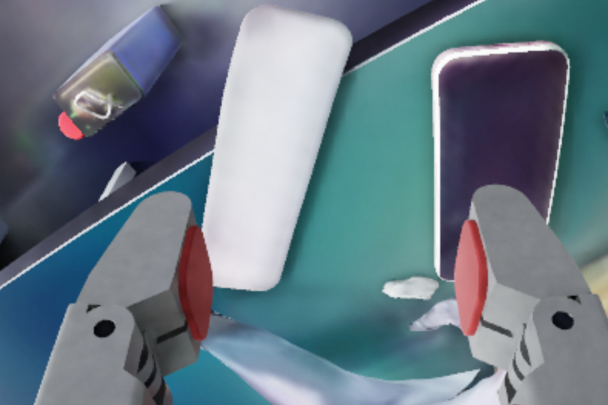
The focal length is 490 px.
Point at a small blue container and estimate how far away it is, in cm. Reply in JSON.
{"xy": [82, 116], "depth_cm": 79.4}
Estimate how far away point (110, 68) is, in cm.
74.6
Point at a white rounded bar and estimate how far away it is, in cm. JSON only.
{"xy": [308, 56], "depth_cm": 23.2}
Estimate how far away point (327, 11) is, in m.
0.992
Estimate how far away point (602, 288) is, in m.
0.315
